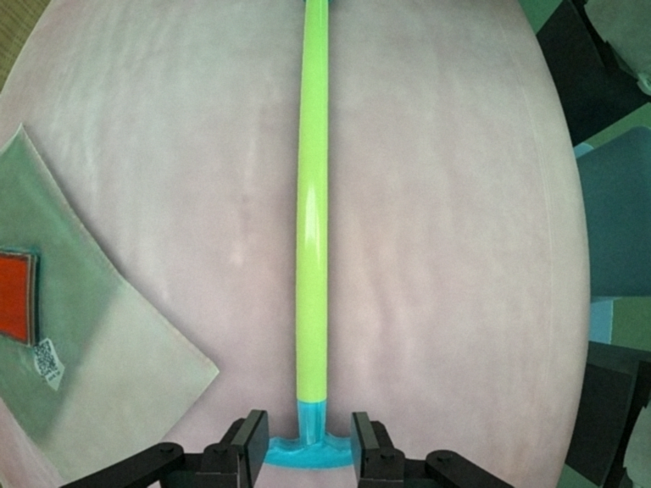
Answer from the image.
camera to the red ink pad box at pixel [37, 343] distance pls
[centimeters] The depth of the red ink pad box at pixel [37, 343] is 16.5 cm.
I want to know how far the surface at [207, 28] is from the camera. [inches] The estimated depth of the surface at [207, 28] from the camera is 8.5 in.
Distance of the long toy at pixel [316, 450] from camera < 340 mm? Yes
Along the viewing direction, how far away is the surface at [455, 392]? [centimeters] The range from the camera to the surface at [455, 392] is 17.9 cm.
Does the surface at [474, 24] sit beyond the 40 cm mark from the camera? No
